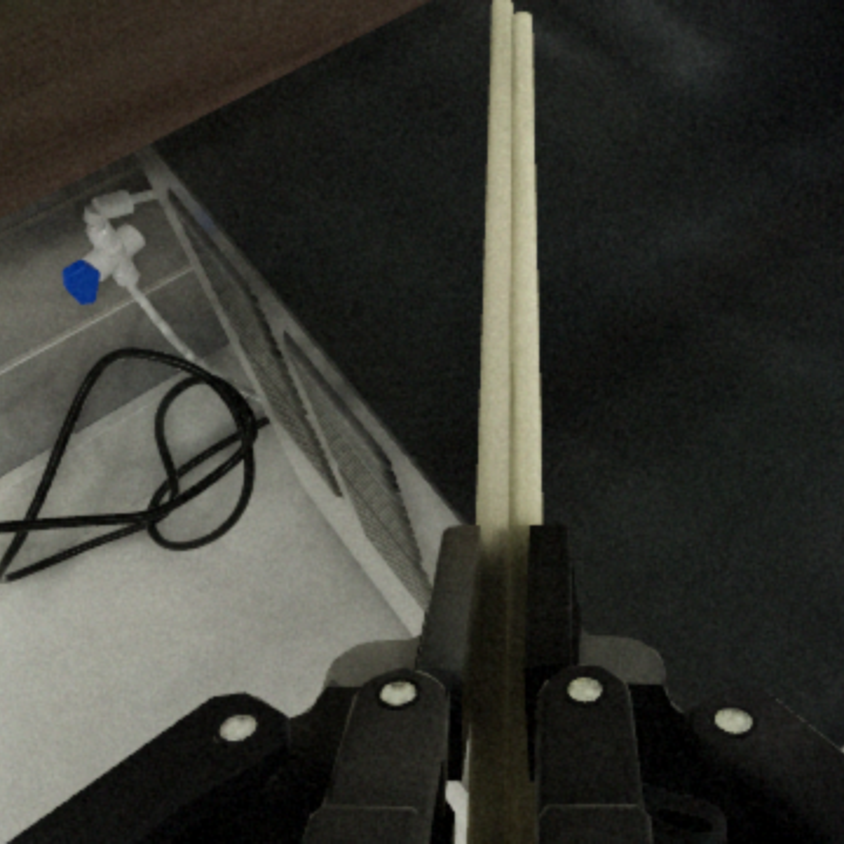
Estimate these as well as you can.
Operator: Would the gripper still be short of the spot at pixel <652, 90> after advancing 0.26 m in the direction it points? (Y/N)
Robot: Y
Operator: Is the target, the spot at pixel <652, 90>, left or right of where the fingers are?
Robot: right
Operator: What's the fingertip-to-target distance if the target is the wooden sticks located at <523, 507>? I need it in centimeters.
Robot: 1.2
